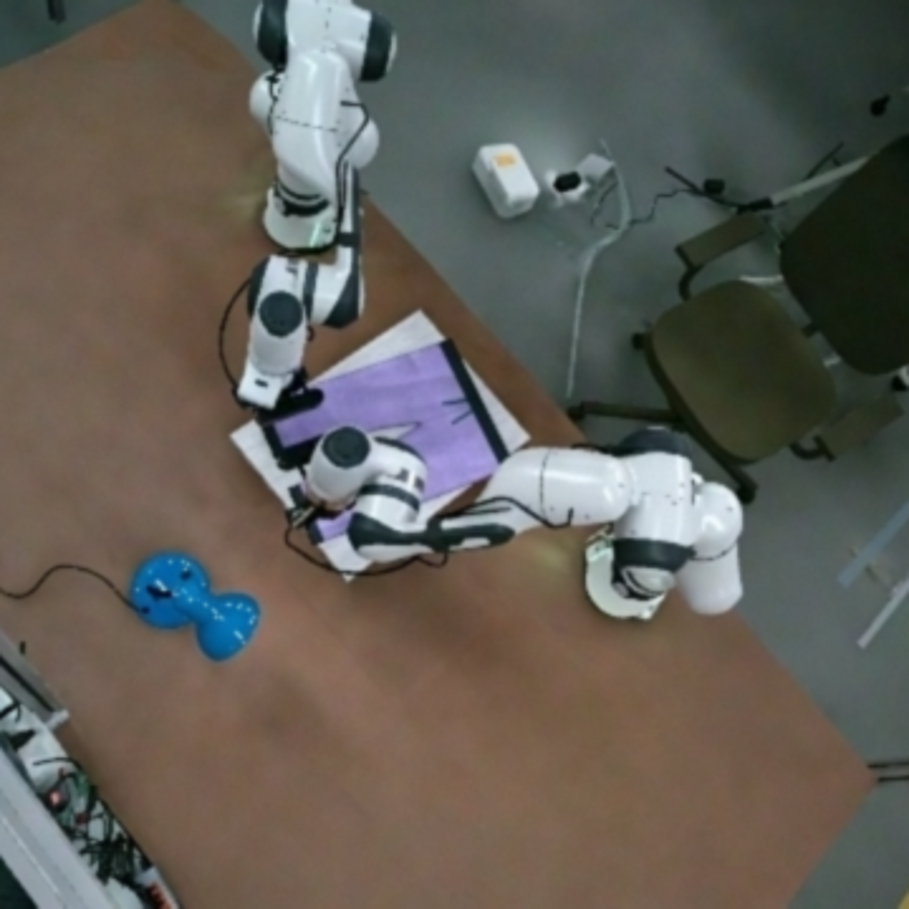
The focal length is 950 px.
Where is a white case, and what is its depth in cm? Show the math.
Location: (518, 193)
Endpoints: (489, 146), (522, 211)
Apparent size = sqrt((522 - 489)^2 + (211 - 146)^2) = 73 px
True size: about 24.2 cm
Distance from the camera = focal length * true size / apparent size = 950 * 24.2 / 73 = 314.9 cm
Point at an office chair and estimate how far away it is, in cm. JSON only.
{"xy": [857, 248], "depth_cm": 238.8}
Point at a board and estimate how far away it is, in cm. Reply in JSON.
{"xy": [410, 332], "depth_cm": 199.6}
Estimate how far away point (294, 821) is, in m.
1.692
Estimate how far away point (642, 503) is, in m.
1.334
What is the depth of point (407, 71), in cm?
329.4
